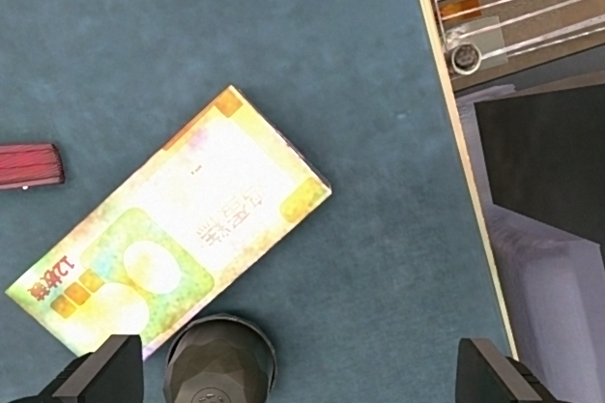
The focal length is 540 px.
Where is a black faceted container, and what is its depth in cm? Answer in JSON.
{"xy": [198, 388], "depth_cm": 34.8}
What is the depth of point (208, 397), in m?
0.348
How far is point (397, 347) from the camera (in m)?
0.425
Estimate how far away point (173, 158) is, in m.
0.342
